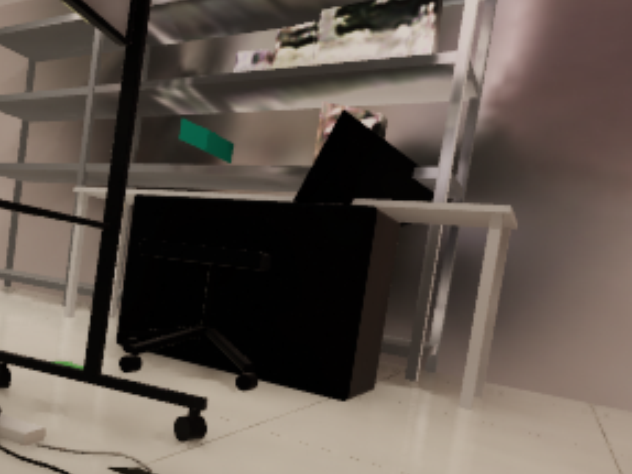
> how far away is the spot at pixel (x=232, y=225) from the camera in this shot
Around 6.7 ft.
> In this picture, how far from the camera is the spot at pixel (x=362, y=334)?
About 6.1 ft.
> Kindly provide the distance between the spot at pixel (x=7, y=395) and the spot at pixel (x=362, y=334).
Best guess: 3.7 ft.
